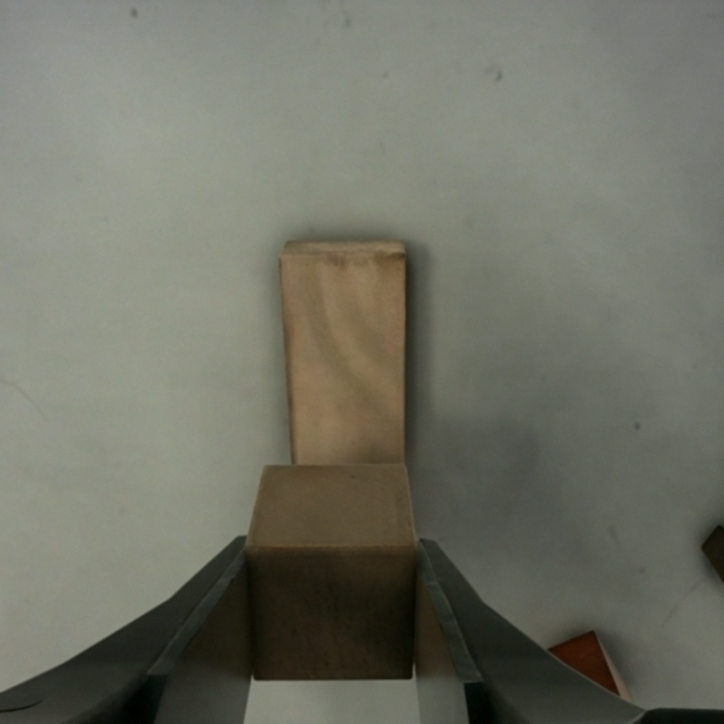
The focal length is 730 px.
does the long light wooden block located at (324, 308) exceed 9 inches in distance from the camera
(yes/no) no
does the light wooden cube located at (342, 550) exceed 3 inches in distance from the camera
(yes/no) yes
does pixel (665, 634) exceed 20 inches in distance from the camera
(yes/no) no
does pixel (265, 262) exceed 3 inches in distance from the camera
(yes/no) yes
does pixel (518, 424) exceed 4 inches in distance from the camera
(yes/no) yes
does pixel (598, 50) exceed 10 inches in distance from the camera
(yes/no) no
